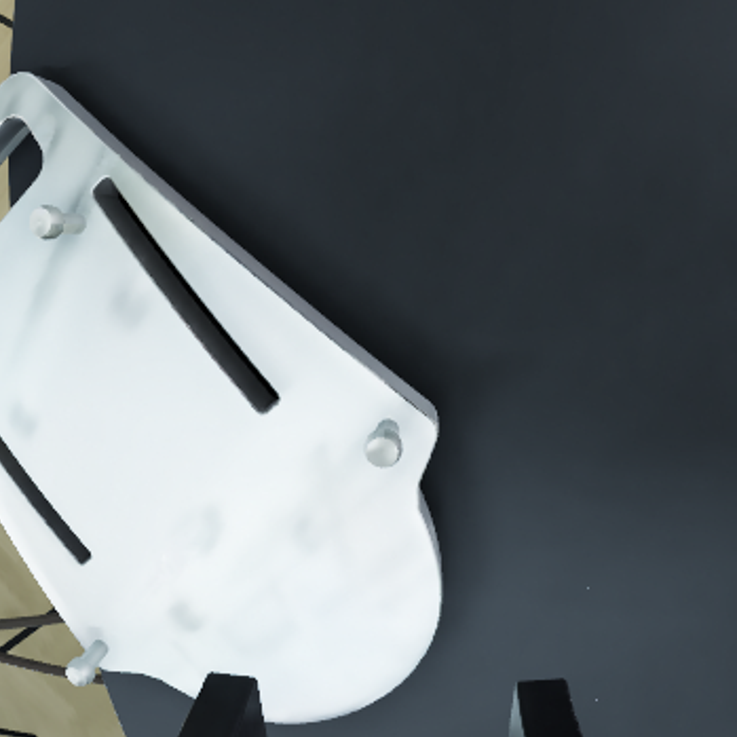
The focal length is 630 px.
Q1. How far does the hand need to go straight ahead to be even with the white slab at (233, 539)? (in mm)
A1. 125 mm.

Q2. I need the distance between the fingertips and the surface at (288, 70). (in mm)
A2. 204 mm.

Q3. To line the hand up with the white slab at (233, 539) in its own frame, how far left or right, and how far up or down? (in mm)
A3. 62 mm left, 32 mm down.

